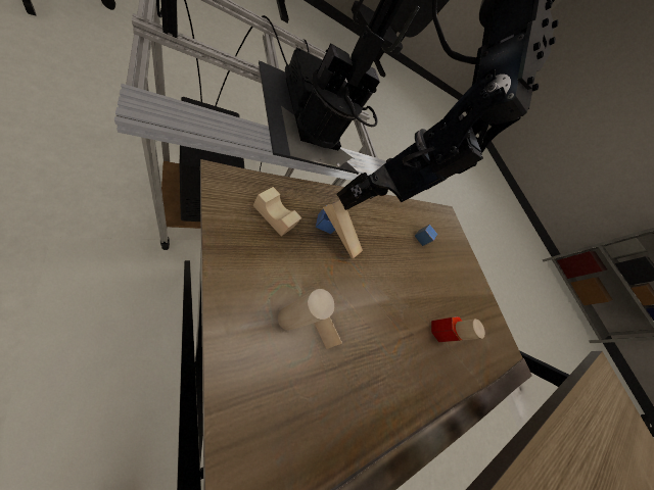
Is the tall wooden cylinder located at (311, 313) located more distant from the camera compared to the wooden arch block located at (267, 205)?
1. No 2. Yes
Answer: 1.
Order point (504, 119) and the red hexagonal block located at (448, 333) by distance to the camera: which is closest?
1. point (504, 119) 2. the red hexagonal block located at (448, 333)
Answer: 1.
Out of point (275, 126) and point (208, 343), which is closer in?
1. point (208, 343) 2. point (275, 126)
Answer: 1.
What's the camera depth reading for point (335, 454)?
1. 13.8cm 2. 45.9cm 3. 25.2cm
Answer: 3.
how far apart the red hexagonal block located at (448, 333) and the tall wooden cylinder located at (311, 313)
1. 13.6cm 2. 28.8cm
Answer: 2.
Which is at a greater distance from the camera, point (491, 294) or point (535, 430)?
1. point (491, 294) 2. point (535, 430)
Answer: 1.
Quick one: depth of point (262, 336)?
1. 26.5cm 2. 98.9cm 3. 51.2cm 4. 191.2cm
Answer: 1.
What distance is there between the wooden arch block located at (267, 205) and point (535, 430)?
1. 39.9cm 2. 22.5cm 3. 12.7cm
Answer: 1.
